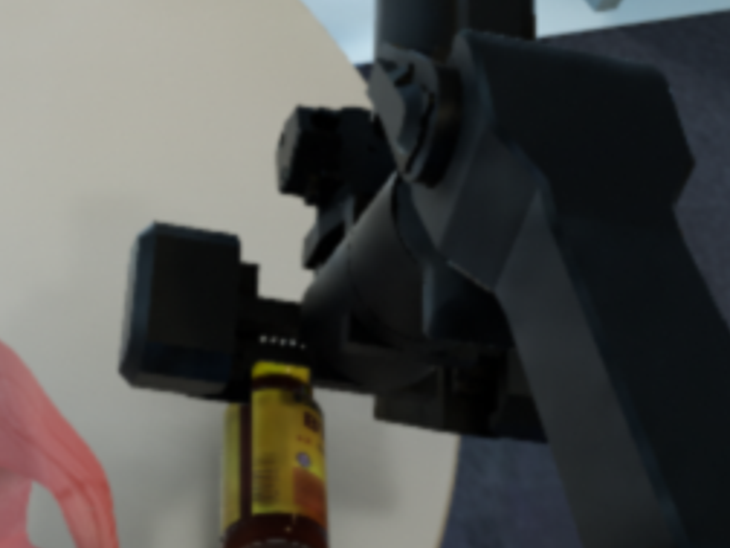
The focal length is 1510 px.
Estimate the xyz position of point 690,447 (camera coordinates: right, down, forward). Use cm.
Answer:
(6.8, 3.7, 32.3)

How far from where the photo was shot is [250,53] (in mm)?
952

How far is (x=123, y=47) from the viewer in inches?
36.17

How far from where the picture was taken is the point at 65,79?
2.903 feet

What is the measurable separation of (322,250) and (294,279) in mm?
259

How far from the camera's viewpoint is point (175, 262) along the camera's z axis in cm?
56.5

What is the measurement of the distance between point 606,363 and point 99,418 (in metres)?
0.439

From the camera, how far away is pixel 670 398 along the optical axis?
13.19 inches

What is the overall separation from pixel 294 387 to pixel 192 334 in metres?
0.185

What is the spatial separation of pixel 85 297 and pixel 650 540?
51.8cm

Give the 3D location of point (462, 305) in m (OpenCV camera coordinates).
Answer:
(0.029, 0.010, 0.465)

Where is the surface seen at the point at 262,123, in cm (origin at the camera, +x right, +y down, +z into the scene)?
(-6.2, -9.1, 91.3)

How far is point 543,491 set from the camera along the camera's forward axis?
218.9cm

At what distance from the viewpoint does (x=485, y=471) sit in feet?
7.148

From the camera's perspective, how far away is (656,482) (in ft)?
1.025

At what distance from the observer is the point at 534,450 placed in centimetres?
223.4
